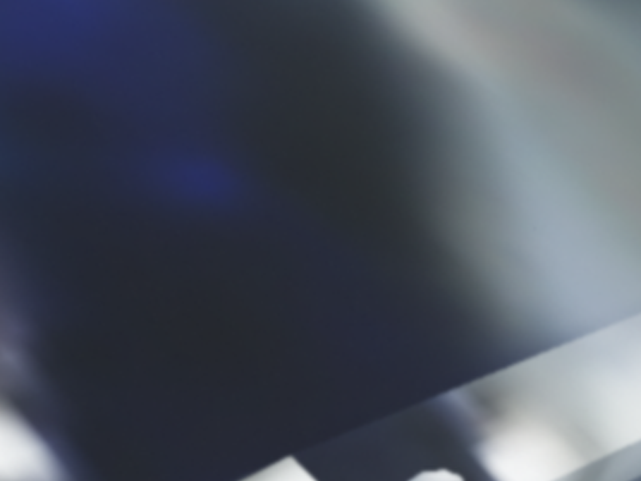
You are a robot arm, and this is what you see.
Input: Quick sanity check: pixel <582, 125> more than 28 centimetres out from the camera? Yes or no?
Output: yes
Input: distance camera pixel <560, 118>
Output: Seen from the camera, pixel <560, 118> lies at a depth of 65.5 centimetres.
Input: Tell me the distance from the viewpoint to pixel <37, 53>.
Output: Pixel <37, 53> sits 61.2 centimetres from the camera.
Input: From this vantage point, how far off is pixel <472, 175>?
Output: Pixel <472, 175> is at a depth of 61.4 centimetres.
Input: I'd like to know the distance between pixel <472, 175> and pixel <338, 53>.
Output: distance from pixel <472, 175> to pixel <338, 53> is roughly 7.5 centimetres
